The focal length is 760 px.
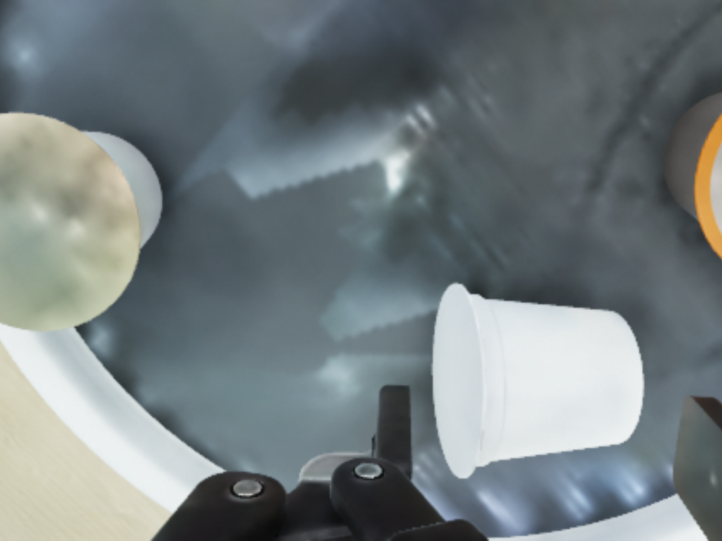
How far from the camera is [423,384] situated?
229 millimetres

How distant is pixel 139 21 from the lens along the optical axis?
0.675ft

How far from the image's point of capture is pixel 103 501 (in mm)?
443

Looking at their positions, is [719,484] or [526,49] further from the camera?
[526,49]

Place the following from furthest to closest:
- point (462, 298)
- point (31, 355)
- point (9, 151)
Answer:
point (31, 355) > point (462, 298) > point (9, 151)

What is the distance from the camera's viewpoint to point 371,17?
203mm

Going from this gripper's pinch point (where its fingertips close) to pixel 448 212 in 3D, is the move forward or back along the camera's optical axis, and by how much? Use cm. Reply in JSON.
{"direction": "forward", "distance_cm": 4.7}

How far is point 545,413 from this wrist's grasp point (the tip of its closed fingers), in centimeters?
1.8

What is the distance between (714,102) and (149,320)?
16.6cm

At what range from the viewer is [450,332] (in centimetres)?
20.6

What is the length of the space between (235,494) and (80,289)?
8.7 centimetres

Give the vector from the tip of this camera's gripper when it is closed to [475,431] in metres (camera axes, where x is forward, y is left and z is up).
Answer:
(0.014, 0.012, -0.005)

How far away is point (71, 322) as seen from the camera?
7.18 inches

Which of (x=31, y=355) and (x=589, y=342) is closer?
(x=589, y=342)

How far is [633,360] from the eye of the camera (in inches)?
7.52

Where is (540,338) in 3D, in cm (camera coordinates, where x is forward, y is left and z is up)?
(18.8, -4.4, -1.7)

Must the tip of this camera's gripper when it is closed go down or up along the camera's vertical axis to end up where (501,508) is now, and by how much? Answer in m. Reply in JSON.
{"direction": "down", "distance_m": 0.040}

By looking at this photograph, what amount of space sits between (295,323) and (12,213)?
0.083 metres

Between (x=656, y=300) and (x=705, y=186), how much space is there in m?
0.058

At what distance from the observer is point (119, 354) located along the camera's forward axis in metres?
0.230

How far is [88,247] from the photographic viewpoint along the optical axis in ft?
0.582

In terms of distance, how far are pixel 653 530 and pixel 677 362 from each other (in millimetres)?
52

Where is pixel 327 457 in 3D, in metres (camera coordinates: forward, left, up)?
(0.135, 0.006, -0.033)

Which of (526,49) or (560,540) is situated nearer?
(526,49)

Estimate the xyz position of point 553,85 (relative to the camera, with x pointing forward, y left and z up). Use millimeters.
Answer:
(205, -52, 50)

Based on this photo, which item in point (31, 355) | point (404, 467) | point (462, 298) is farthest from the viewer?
point (31, 355)

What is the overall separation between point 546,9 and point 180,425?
16.1 cm
